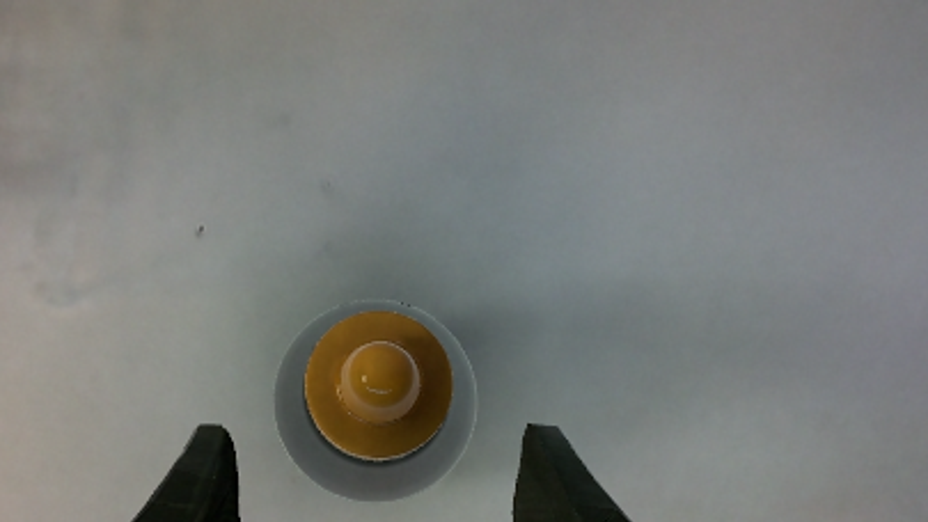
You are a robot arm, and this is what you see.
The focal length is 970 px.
What's the camera's distance to pixel (789,5)? (Unit: inches) Round it. Number only.
14
Looking at the gripper, is pixel (789,5) off to its left or its right?
right
